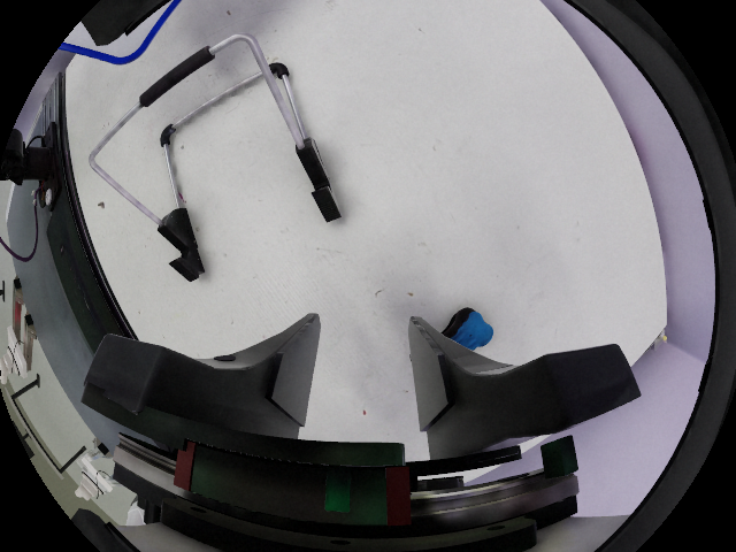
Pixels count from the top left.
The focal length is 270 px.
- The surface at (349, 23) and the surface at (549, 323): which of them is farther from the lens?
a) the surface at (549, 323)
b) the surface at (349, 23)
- a) the surface at (549, 323)
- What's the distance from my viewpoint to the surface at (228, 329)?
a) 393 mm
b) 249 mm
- b) 249 mm
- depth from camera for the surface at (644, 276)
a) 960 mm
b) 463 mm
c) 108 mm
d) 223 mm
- d) 223 mm
